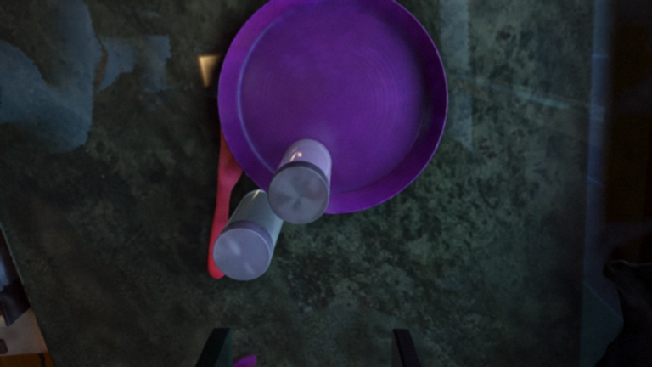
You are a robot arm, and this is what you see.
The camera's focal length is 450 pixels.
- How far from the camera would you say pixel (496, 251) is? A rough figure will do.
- 42 cm
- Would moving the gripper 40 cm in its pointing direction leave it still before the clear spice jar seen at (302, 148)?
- nope
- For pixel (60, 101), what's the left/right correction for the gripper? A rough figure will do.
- 22 cm left
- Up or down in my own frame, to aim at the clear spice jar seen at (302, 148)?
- up
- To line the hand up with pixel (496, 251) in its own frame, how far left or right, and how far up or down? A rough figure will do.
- 17 cm right; 5 cm down
